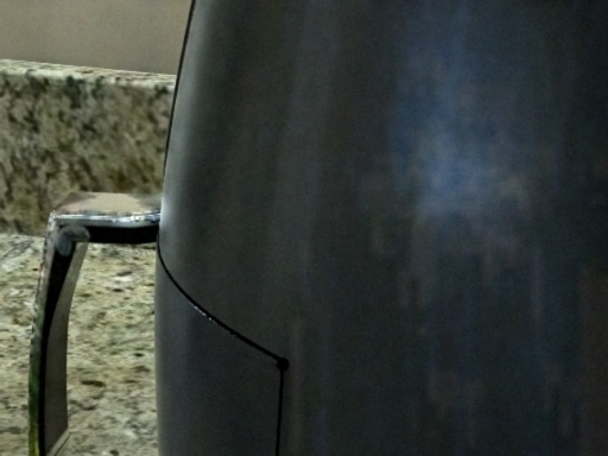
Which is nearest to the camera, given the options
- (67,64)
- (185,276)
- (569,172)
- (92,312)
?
(569,172)

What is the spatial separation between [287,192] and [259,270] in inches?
1.17

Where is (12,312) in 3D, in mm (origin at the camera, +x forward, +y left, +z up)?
(1118, 162, -47)

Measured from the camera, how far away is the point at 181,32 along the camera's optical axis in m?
1.186

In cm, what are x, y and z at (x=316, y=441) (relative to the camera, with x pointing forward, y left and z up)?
(67.8, -0.4, -7.2)

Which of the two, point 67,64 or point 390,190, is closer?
point 390,190

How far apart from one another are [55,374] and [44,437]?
0.026 metres

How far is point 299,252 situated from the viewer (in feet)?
2.192

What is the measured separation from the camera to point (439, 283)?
653 mm

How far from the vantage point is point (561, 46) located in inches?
24.92

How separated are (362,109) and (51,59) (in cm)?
58.7

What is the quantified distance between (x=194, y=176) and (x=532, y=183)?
126 millimetres

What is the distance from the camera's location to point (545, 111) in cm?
63.6

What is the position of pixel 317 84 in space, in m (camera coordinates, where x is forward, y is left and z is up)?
(0.657, -0.004, 0.047)

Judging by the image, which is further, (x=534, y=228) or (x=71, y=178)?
(x=71, y=178)

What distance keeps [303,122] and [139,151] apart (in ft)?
1.783

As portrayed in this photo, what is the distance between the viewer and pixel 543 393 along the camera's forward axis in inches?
25.71

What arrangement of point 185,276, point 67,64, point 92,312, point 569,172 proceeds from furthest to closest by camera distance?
point 67,64, point 92,312, point 185,276, point 569,172

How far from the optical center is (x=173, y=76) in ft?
3.905

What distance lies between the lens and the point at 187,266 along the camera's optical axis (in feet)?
2.315

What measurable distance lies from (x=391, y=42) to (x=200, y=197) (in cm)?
9.5

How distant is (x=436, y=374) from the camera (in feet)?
2.162

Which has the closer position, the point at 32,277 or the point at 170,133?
the point at 170,133
